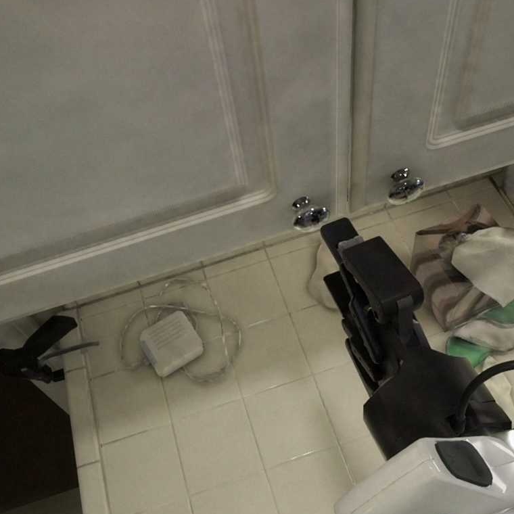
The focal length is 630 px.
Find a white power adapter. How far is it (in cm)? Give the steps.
Position in the image: (175, 345)
Edges: (148, 357), (193, 329)
Span in the image = √((193 - 148)² + (357 - 329)²) = 53 px
Real span ≈ 8.1 cm
Depth = focal length × real span / span in the image = 630 × 8.1 / 53 = 96.3 cm
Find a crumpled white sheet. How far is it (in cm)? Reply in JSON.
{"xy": [490, 260], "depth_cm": 82.9}
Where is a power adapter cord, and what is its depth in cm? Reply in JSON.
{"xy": [222, 328], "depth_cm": 91.5}
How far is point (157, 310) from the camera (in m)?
1.040
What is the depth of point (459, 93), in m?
0.453
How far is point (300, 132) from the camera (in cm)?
43.2
